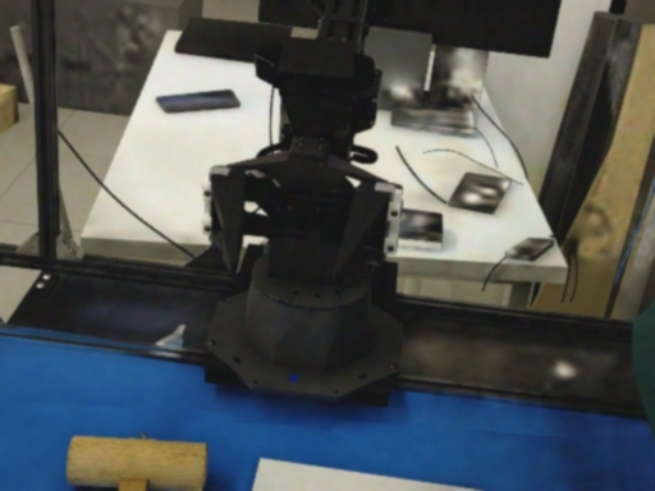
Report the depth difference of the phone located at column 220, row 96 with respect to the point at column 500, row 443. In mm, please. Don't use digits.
seven hundred eighty-one millimetres
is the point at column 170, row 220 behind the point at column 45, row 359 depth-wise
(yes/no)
yes
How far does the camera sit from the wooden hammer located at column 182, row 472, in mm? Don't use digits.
eight hundred seventy-eight millimetres
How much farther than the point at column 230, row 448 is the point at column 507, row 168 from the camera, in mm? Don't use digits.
six hundred ninety-four millimetres
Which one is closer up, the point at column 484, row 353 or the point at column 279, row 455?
the point at column 279, row 455
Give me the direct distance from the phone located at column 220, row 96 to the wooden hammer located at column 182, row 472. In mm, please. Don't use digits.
one thousand eighteen millimetres
